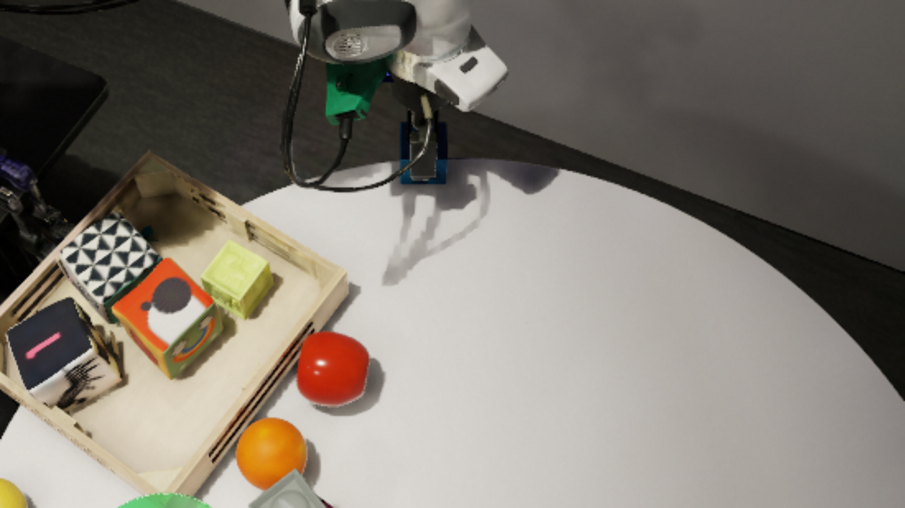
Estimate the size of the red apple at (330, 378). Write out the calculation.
Real size ≈ 7.4 cm
Edge pixels: (327, 405), (338, 332)
Size in the image = sqrt((338 - 327)^2 + (405 - 332)^2) = 74 px
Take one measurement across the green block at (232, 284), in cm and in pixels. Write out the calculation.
Real size ≈ 7.2 cm
Edge pixels: (218, 304), (255, 254)
Size in the image = sqrt((255 - 218)^2 + (304 - 254)^2) = 62 px
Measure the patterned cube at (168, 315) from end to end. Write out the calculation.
Real size ≈ 9.9 cm
Edge pixels: (138, 285), (203, 350)
Size in the image = sqrt((203 - 138)^2 + (350 - 285)^2) = 92 px
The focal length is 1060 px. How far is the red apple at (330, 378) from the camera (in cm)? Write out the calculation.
Distance from the camera = focal length * real size / size in the image = 1060 * 7.4 / 74 = 106.0 cm
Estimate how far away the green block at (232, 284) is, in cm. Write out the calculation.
Distance from the camera = focal length * real size / size in the image = 1060 * 7.2 / 62 = 123.1 cm
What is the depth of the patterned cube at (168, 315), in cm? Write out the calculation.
Distance from the camera = focal length * real size / size in the image = 1060 * 9.9 / 92 = 114.1 cm
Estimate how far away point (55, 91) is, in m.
1.313
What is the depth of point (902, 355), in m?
1.912
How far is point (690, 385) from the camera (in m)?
1.117
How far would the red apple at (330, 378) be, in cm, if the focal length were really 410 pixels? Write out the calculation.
Distance from the camera = focal length * real size / size in the image = 410 * 7.4 / 74 = 41.0 cm
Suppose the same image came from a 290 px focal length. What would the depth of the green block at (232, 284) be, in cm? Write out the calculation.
Distance from the camera = focal length * real size / size in the image = 290 * 7.2 / 62 = 33.7 cm
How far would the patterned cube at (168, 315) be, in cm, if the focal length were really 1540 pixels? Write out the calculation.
Distance from the camera = focal length * real size / size in the image = 1540 * 9.9 / 92 = 165.7 cm
